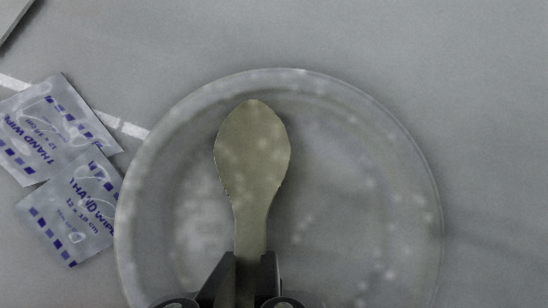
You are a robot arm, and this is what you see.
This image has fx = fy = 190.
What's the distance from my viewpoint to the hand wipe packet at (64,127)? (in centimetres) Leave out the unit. 10.0
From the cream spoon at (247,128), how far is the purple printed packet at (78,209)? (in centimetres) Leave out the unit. 9.8
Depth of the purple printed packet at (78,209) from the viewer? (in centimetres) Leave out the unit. 9.6
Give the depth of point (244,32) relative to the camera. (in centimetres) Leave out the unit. 10.4
